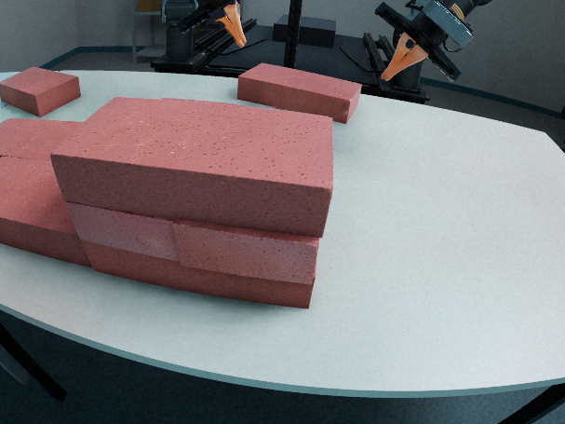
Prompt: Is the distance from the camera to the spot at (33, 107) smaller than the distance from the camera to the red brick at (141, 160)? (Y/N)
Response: N.

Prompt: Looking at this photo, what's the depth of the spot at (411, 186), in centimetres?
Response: Looks like 51.3 cm.

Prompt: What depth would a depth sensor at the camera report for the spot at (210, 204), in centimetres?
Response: 26.7 cm from the camera.

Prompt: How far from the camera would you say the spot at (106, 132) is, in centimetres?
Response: 28.4 cm or so.

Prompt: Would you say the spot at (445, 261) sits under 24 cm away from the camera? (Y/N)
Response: N.

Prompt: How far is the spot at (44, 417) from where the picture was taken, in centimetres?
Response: Depth: 79.5 cm.

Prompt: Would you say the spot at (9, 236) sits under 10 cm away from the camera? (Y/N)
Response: N.

